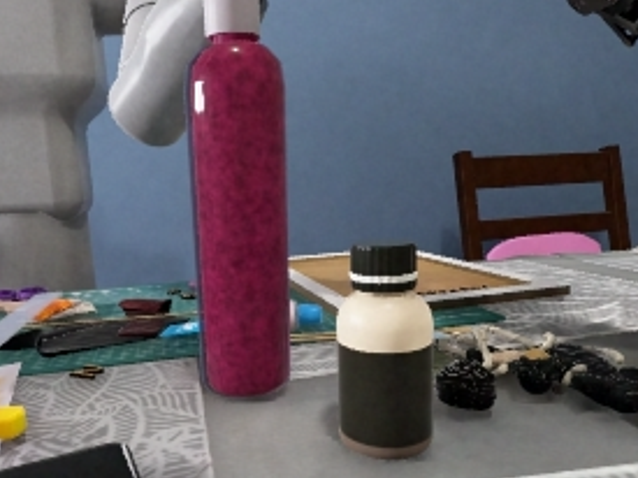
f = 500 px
Input: From where this photo was taken, how far away is pixel (x=135, y=100)?
Output: Approx. 502 millimeters.
Input: How far back from the lens is the white framed board located at (x=504, y=281)?
Output: Approx. 560 millimeters.
Input: farther from camera: the magenta bottle located at (x=249, y=77) than pixel (x=525, y=235)?
Output: No.
Input: ok so pixel (x=52, y=247) and pixel (x=302, y=414), which one is further away from the camera in this shot
Output: Pixel (x=52, y=247).
Input: How far away does pixel (x=302, y=121) sit from the point where this was shot?
Output: Approx. 1211 millimeters.
